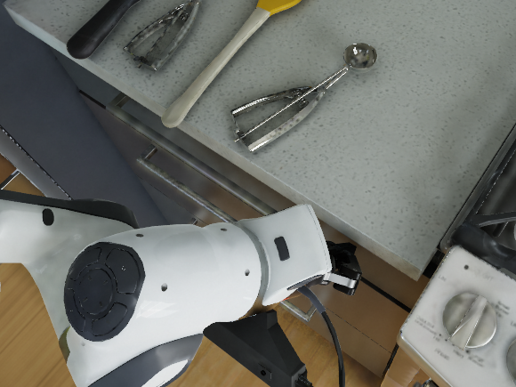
Prompt: how wide the range knob @ <471, 322> is, in centimetres?
Response: 5.0 cm.

Prompt: depth from camera for the range knob @ <471, 322>
In centimetres, please.
Response: 51.5 cm.

